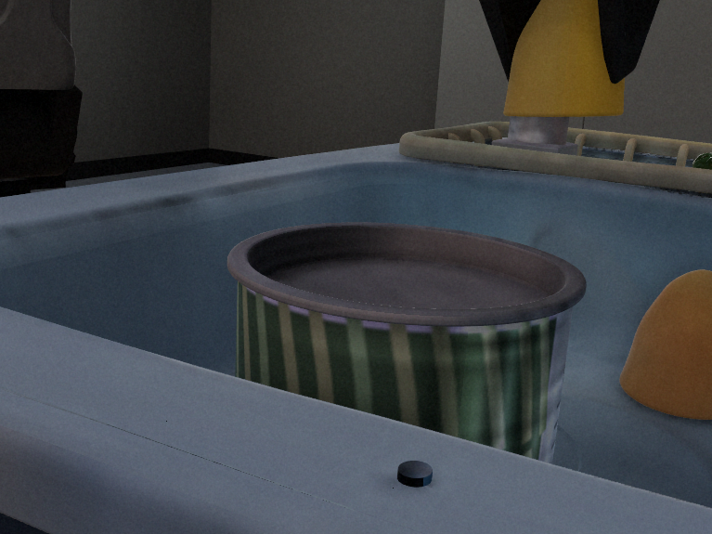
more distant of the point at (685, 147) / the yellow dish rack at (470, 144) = point at (685, 147)
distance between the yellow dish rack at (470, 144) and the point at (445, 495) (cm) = 24.6
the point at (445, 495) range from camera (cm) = 7.7
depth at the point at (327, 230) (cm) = 17.5
